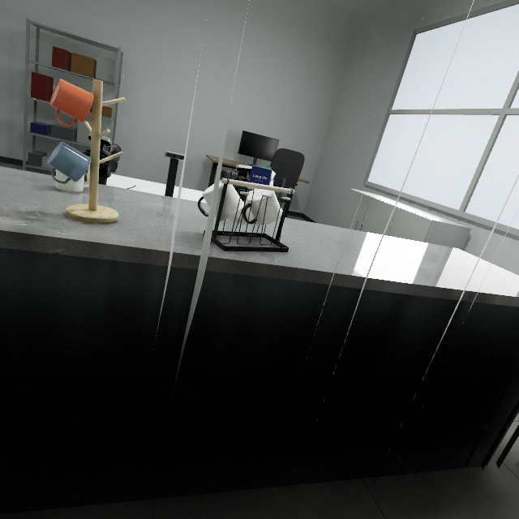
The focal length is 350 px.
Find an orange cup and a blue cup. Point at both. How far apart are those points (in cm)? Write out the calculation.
Orange cup: at (81, 100), depth ≈ 79.2 cm
Blue cup: at (70, 166), depth ≈ 83.2 cm
Gap in the image plane ≈ 14.5 cm
Depth gap = 83.2 − 79.2 = 4.0 cm
Straight-line distance = √(gap in the image plane² + depth gap²) = √(14.5² + 4.0²) = 15.0 cm
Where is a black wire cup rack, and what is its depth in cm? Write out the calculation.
Position in the image: (227, 181)
Edges: (248, 251), (259, 184)
Size in pixels = √((259 − 248)² + (251 − 184)²) = 68 px
Physical size ≈ 18.9 cm
Distance from the camera = focal length × physical size / size in pixels = 350 × 18.9 / 68 = 97.3 cm
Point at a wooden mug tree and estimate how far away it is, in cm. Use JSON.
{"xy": [85, 211], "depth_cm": 91.0}
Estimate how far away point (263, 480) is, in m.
1.23
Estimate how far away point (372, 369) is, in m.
1.17
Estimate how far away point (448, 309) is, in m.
1.16
